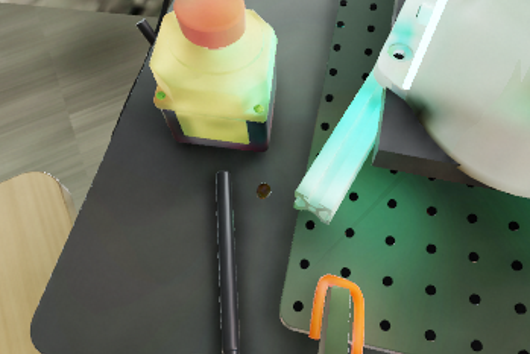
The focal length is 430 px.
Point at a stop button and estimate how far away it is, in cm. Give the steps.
Position in the image: (214, 102)
Edge pixels: (151, 57), (276, 72)
Size in the image = √((276 - 151)² + (72 - 57)²) = 126 px
True size ≈ 8.4 cm
Distance = focal length · true size / size in the image = 430 · 8.4 / 126 = 28.7 cm
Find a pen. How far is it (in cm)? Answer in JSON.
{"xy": [223, 192], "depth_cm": 29.7}
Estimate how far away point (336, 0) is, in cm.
40.0
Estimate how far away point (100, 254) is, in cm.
28.9
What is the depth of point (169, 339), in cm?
26.2
